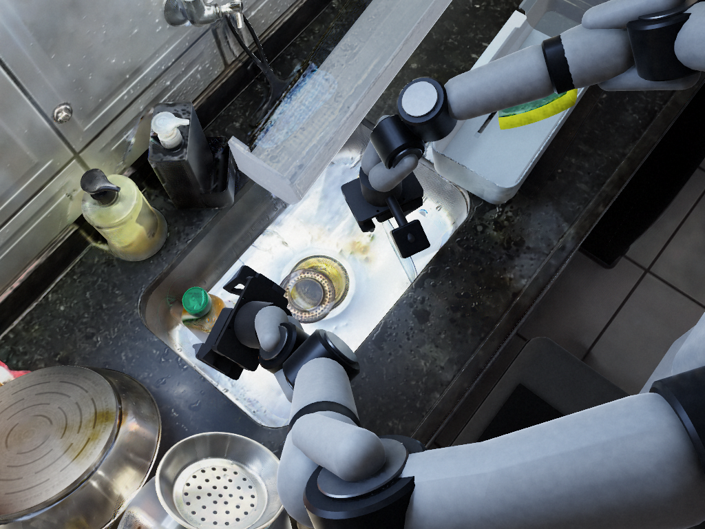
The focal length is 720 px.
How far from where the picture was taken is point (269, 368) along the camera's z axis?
0.78m

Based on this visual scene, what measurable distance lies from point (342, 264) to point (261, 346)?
0.38 metres

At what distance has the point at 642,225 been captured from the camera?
165.6cm

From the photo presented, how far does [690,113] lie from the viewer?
1289 mm

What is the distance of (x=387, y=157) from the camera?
35.45 inches

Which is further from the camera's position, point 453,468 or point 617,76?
point 617,76

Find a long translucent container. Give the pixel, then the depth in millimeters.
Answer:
(341, 84), 1097 millimeters

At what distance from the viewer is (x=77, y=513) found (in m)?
0.77

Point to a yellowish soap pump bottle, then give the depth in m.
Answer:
(139, 235), 0.970 m

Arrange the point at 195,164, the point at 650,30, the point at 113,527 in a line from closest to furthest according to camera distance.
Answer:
the point at 650,30
the point at 113,527
the point at 195,164

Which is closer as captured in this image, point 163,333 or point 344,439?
point 344,439

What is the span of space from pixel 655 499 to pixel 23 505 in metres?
0.64

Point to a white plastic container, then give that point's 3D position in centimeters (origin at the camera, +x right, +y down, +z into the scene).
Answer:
(494, 195), at (19.4, -9.4, 98.4)

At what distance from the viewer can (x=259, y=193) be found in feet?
3.65

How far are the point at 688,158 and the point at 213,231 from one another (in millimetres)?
921

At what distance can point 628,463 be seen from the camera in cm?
39.9

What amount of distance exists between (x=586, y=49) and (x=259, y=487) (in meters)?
0.59

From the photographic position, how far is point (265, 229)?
1.17 meters

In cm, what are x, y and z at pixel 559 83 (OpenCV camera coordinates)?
(23.4, -20.5, 81.6)

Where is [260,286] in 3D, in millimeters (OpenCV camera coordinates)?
(-114, 27, 891)
